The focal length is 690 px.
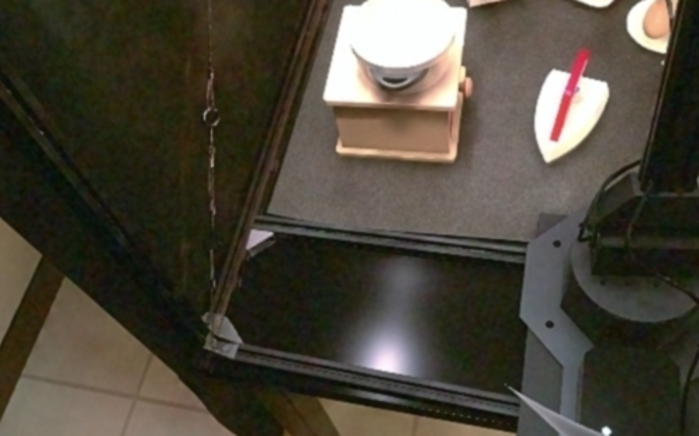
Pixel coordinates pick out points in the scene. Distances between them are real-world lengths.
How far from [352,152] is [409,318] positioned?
22.9 centimetres

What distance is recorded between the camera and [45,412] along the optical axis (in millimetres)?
1568

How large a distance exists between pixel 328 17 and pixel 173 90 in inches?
16.83

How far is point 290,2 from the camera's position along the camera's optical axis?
3.008 ft

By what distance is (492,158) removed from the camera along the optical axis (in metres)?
0.849

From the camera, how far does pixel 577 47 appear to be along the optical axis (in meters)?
0.919

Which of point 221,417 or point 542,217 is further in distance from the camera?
point 221,417

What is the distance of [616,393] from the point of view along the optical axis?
0.618 m

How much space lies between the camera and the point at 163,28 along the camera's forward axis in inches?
23.92

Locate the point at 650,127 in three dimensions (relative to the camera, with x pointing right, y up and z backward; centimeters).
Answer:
(23.0, 6.9, -53.2)

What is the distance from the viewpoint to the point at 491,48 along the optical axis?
93.7 centimetres

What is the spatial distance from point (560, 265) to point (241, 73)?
1.341 ft

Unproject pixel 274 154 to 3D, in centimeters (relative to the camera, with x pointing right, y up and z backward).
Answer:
(-9.3, 8.0, -87.2)

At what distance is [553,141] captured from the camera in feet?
2.687

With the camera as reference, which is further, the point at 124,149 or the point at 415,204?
the point at 415,204

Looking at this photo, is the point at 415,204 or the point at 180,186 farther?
the point at 415,204

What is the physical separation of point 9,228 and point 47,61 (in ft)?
3.990
